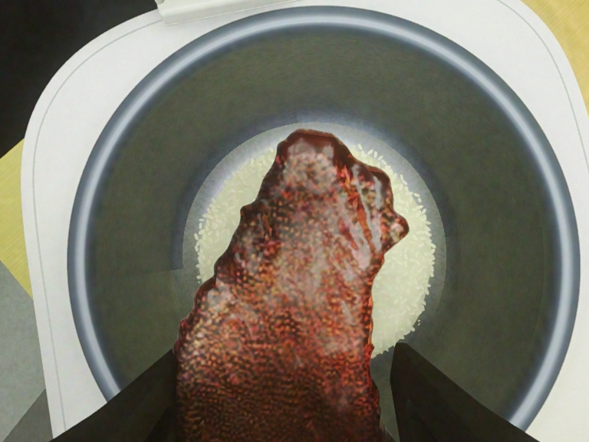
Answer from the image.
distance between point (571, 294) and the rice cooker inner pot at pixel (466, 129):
0.09 metres
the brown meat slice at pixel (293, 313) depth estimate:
0.10 metres
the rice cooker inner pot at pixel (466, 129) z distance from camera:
0.19 metres
